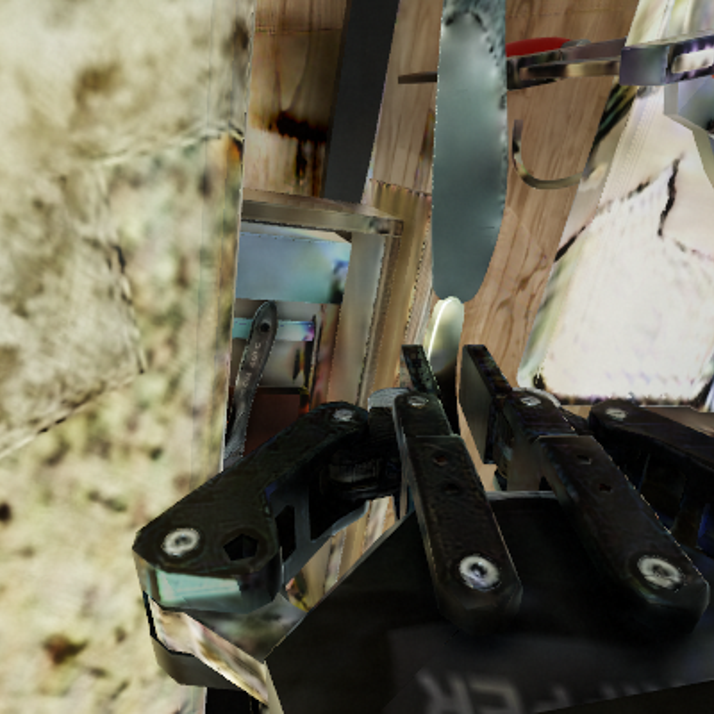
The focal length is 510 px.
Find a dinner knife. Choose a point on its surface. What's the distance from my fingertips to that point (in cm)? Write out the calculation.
Where the fingertips would meet: pixel (440, 372), depth ~ 17.0 cm
Dinner knife: pixel (463, 75), depth ~ 13.3 cm
Ahead = object depth - fingertip depth = 13.3 - 17.0 = -3.7 cm
Right of the fingertips ~ 0.0 cm
Down from the fingertips ~ -7.9 cm
Straight-line distance = sqrt(ahead**2 + right**2 + down**2) = sqrt((-3.7)**2 + 0.0**2 + (-7.9)**2) = 8.7 cm
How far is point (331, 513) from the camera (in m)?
0.12
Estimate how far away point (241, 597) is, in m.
0.08
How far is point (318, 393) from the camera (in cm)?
51.8
